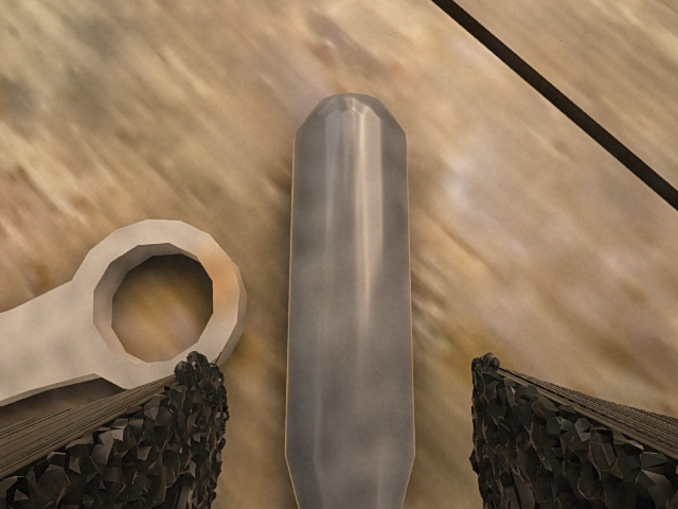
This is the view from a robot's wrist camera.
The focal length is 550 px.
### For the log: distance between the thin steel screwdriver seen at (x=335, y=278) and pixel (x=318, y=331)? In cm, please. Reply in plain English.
Approximately 1.0 centimeters.

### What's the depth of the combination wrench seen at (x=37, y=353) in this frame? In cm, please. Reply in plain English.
10.9 centimeters.

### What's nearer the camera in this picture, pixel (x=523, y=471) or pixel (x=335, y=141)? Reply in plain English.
Pixel (x=523, y=471), it seems.

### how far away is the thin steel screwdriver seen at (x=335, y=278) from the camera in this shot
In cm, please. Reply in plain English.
Its depth is about 9.7 centimeters.

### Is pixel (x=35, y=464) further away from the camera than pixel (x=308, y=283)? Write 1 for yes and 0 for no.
0

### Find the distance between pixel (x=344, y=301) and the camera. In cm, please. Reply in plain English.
About 9.6 centimeters.

